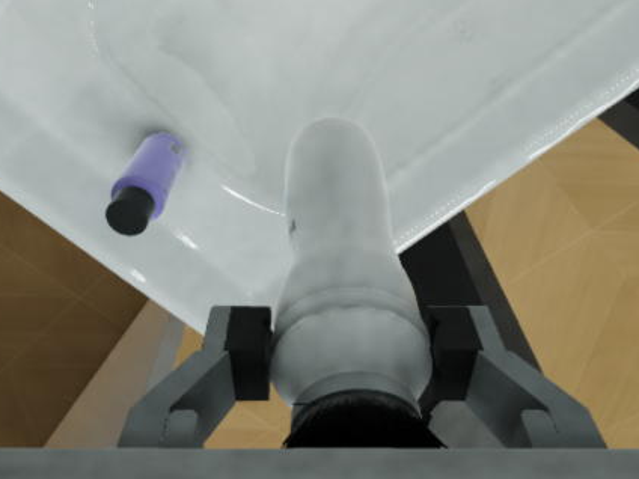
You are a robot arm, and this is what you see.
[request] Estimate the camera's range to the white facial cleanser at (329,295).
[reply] around 12.1 cm
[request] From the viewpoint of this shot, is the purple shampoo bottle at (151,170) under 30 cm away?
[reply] no
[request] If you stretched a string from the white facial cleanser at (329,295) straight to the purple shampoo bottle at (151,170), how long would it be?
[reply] around 32.5 cm
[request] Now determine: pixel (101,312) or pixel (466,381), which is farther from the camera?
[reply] pixel (101,312)
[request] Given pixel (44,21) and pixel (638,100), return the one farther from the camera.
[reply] pixel (638,100)
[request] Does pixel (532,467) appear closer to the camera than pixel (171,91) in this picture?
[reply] yes
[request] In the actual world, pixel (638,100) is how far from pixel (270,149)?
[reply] around 51.2 cm
